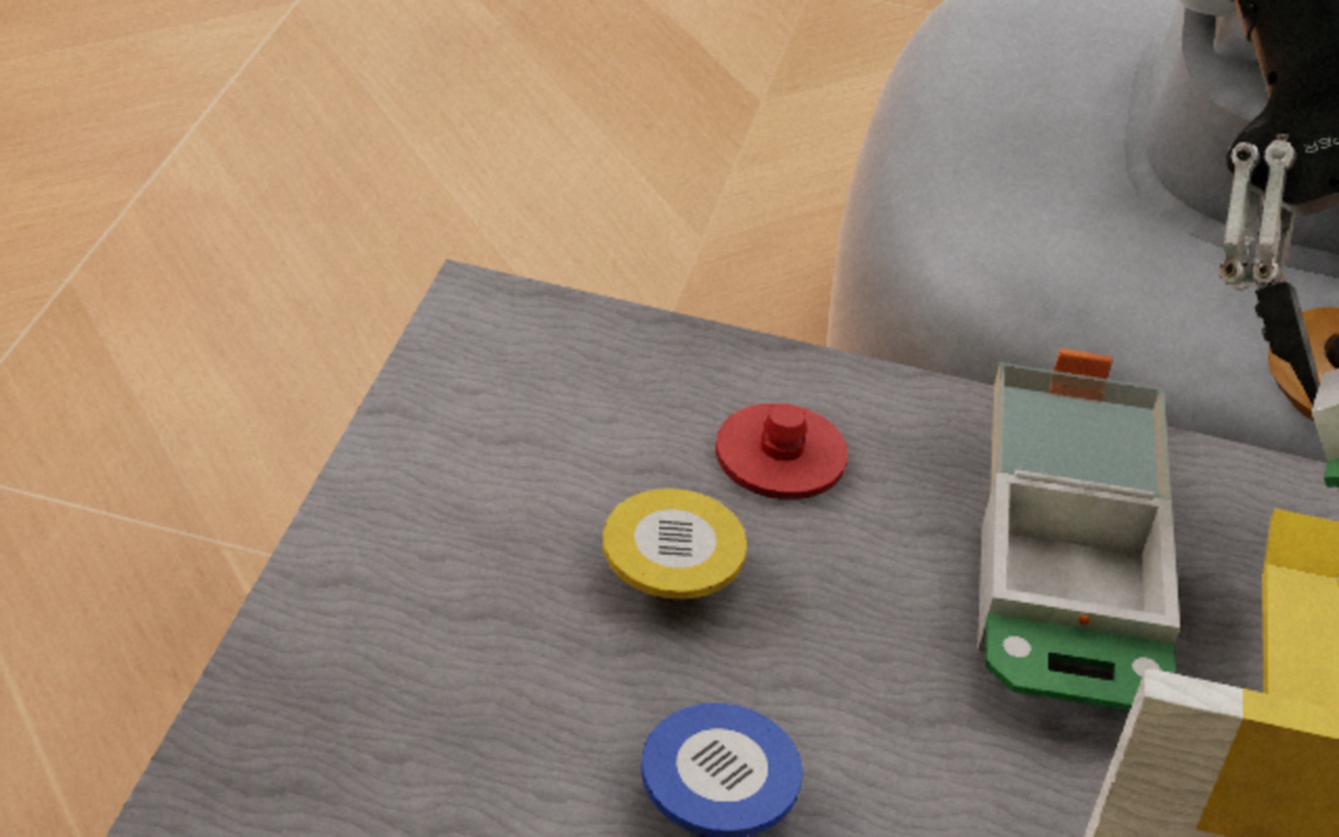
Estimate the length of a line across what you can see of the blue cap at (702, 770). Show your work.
Actual size ~ 6.1 cm
Edge pixels: (640, 770), (802, 770)
Size in pixels = 802 - 640 = 162 px
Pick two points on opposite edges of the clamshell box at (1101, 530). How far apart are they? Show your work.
Actual size ~ 8.1 cm
Edge pixels: (981, 526), (1173, 533)
Size in pixels = sqrt((1173 - 981)**2 + (533 - 526)**2) = 192 px
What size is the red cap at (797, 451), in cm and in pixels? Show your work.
Actual size ~ 6.0 cm
Edge pixels: (715, 451), (847, 451)
Size in pixels = 847 - 715 = 132 px
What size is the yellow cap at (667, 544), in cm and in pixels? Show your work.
Actual size ~ 6.0 cm
Edge pixels: (602, 544), (746, 544)
Size in pixels = 746 - 602 = 144 px
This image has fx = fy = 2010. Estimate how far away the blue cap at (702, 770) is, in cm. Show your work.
Distance from the camera = focal length * actual size / size in pixels = 2010 * 6.1 / 162 = 75.7 cm
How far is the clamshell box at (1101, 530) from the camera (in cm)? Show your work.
Distance from the camera = focal length * actual size / size in pixels = 2010 * 8.1 / 192 = 84.8 cm
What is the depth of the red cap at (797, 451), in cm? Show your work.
Distance from the camera = focal length * actual size / size in pixels = 2010 * 6.0 / 132 = 91.4 cm
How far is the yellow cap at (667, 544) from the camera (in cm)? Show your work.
Distance from the camera = focal length * actual size / size in pixels = 2010 * 6.0 / 144 = 83.8 cm
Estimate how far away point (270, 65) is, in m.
1.60
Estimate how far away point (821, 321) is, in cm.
141.9
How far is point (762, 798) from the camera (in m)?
0.74
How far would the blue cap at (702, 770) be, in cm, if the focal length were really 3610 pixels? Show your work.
Distance from the camera = focal length * actual size / size in pixels = 3610 * 6.1 / 162 = 135.9 cm
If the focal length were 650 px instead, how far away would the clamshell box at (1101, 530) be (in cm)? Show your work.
Distance from the camera = focal length * actual size / size in pixels = 650 * 8.1 / 192 = 27.4 cm
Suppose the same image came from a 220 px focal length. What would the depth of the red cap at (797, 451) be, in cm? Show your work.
Distance from the camera = focal length * actual size / size in pixels = 220 * 6.0 / 132 = 10.0 cm
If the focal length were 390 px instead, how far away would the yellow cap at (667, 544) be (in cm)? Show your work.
Distance from the camera = focal length * actual size / size in pixels = 390 * 6.0 / 144 = 16.2 cm
